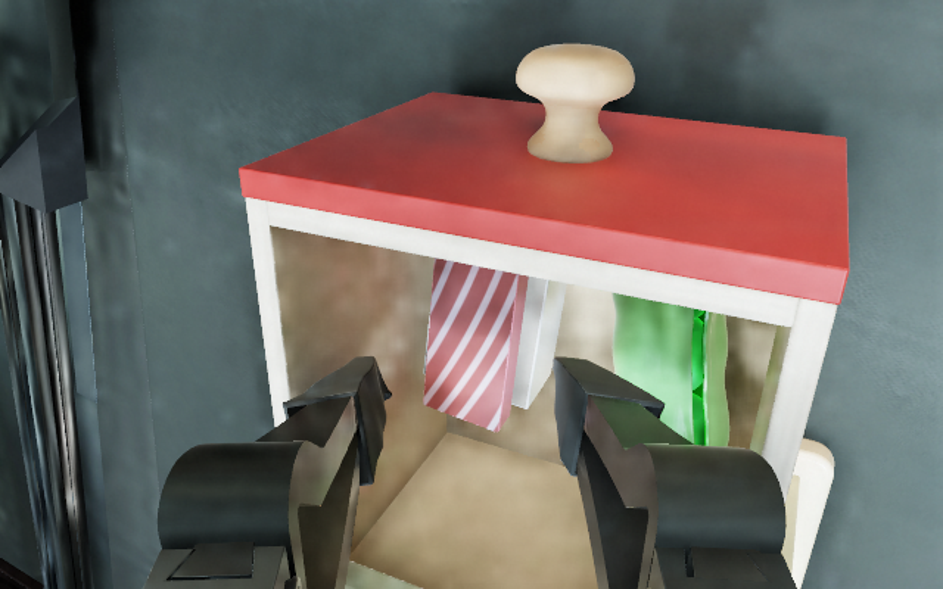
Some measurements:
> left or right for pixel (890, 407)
right
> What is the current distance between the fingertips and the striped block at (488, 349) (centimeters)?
1.7 centimeters
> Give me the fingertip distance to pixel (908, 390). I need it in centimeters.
12.5 centimeters
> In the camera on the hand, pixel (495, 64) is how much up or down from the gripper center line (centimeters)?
up 7.1 centimeters
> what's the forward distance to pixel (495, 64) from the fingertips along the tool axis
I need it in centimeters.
6.3 centimeters
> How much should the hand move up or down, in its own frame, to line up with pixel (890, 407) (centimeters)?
down 1.9 centimeters
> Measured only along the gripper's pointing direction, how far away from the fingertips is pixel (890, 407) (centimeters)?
1.7 centimeters
